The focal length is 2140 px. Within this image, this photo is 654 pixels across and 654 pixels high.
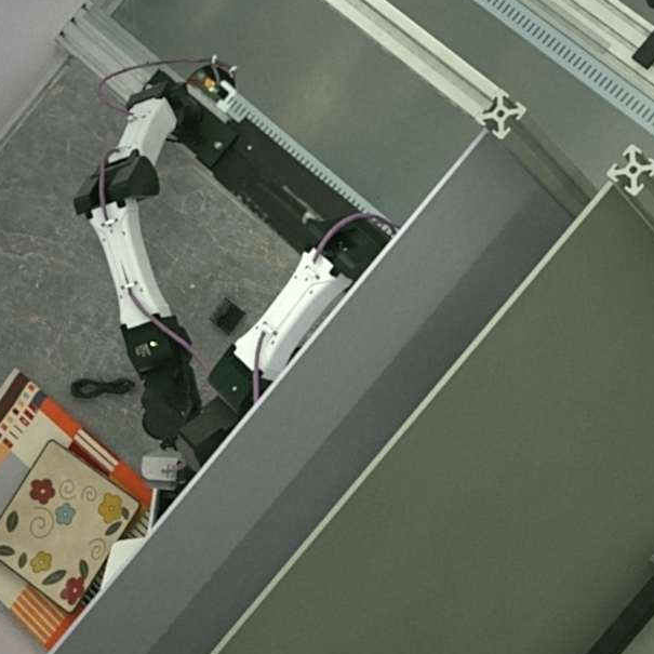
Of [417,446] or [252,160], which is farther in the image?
[252,160]

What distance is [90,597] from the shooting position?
3341 mm

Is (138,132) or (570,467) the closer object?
(570,467)

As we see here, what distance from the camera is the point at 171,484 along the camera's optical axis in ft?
10.164

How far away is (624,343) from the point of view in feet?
8.061

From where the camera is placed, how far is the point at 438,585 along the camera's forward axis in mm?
2521

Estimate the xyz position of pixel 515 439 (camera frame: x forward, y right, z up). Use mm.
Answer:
(2409, 212, -127)

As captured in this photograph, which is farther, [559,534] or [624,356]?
[559,534]

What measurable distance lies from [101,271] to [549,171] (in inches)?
53.68

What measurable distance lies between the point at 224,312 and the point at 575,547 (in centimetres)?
82.4

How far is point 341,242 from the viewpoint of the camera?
2.828 metres

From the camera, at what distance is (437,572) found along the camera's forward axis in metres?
2.494

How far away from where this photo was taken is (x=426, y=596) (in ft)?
8.255

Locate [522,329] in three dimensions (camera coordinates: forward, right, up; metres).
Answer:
(2.241, 0.205, -0.002)

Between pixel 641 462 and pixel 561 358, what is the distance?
0.434m

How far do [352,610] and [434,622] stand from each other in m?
0.223

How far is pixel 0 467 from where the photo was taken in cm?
346.7
